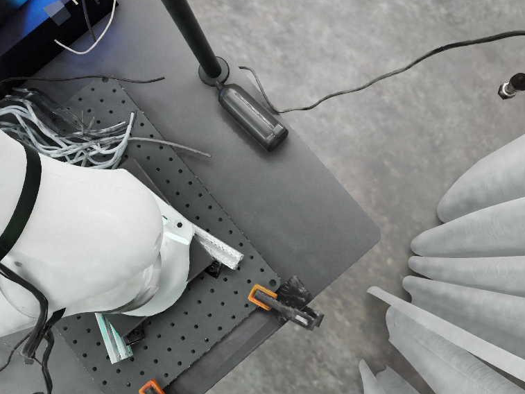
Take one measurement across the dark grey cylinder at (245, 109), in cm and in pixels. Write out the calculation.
True size ≈ 14.5 cm
Edge pixels: (216, 81), (280, 143)
Size in pixels = √((280 - 216)² + (143 - 81)²) = 89 px
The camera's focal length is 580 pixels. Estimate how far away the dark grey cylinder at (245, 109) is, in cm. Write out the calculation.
Depth = focal length × true size / size in pixels = 580 × 14.5 / 89 = 94.5 cm
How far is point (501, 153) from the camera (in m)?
1.338
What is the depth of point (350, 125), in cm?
174.9
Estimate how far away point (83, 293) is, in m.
0.497
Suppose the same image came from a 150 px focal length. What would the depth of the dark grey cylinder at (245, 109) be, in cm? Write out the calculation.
Depth = focal length × true size / size in pixels = 150 × 14.5 / 89 = 24.4 cm
